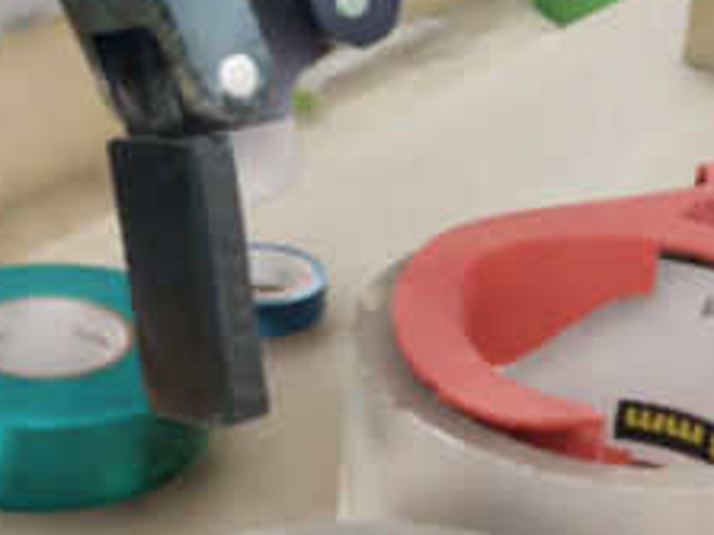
How far off is the red tape dispenser at column 513, row 257 from whoever took this picture in cm? Just the number.
Answer:
39
quick check: the surface at column 228, row 94 or the surface at column 72, row 446 closer to cam?
Answer:
surface at column 228, row 94
So how far is the surface at column 72, row 446 from the red tape dispenser at column 513, row 257 in cm? Just the number.
Answer:
9
how far the surface at column 219, row 81 from the surface at column 344, row 475
Report lengths in cm. Just the number.
Answer:
14
Distance from the surface at column 539, row 504 to the surface at column 616, row 62 in cm? Just the number.
Answer:
34
